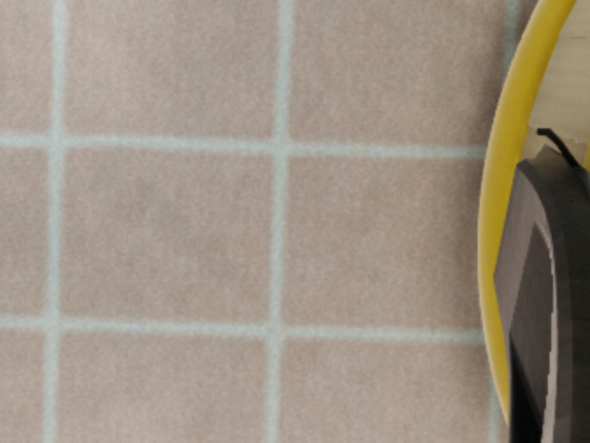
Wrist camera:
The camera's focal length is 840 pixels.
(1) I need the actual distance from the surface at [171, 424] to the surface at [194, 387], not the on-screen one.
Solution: 0.4 inches
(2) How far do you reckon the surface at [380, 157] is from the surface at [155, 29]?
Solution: Looks like 2.1 inches.
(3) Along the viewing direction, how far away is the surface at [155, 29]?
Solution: Looks like 6.7 inches.
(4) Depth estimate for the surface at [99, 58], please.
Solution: 6.7 inches or so.
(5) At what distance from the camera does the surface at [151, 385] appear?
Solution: 7.2 inches or so.
